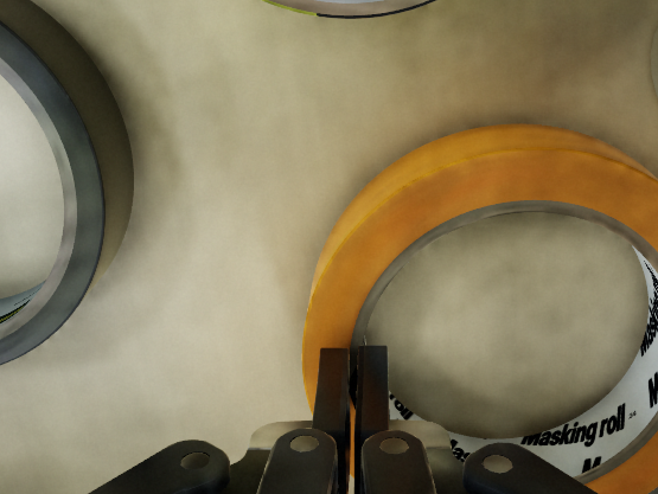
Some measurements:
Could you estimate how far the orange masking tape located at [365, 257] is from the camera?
18.6 cm
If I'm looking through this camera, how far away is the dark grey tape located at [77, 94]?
18.0 cm
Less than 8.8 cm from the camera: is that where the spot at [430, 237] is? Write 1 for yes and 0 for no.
0
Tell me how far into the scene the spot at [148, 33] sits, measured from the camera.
19.4 cm
